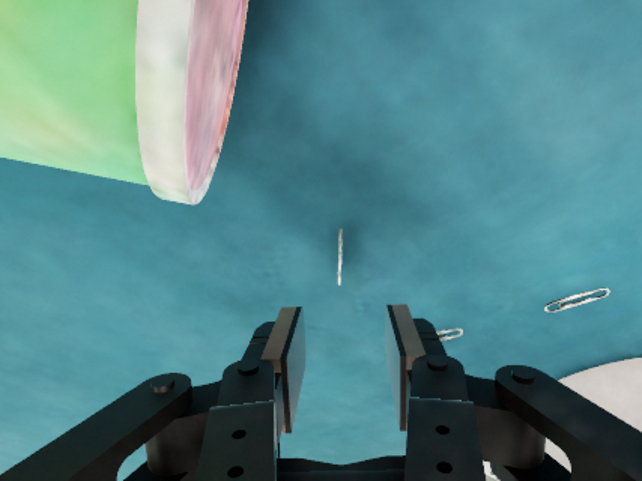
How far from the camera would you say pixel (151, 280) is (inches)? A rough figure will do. Its depth is about 8 inches.
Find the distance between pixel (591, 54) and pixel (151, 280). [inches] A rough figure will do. Around 7 inches.
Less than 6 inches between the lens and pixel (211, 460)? Yes
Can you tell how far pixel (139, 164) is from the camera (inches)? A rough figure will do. 3 inches or so.
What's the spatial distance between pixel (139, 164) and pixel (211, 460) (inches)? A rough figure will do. About 2 inches apart.
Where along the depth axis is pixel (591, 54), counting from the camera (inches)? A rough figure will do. Around 5 inches.
